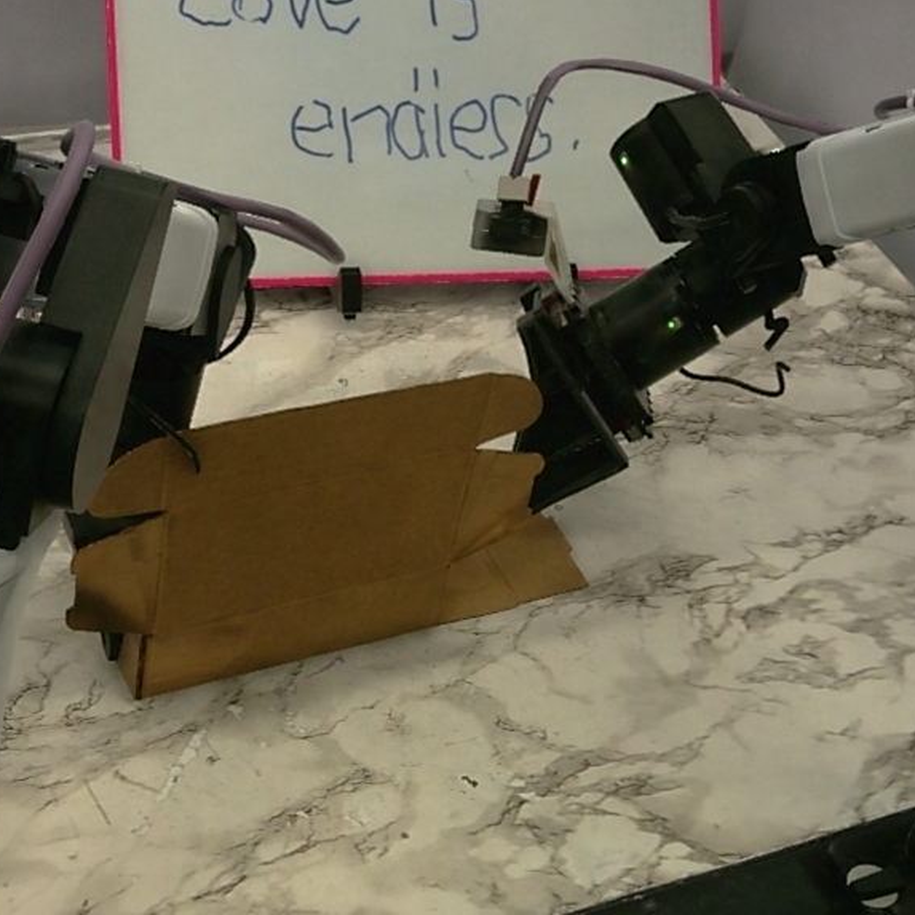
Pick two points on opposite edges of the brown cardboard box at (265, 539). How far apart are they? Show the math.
Physical size ≈ 26.2 cm
Endpoints: (75, 586), (540, 472)
Size in pixels = √((540 − 75)² + (586 − 472)²) = 479 px
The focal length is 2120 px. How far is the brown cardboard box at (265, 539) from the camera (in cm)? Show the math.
Distance = focal length × physical size / size in pixels = 2120 × 26.2 / 479 = 116.0 cm
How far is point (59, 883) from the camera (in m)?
1.045
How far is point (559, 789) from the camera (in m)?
1.145
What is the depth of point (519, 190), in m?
1.159
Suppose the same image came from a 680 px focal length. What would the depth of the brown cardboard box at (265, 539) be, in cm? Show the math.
Distance = focal length × physical size / size in pixels = 680 × 26.2 / 479 = 37.2 cm
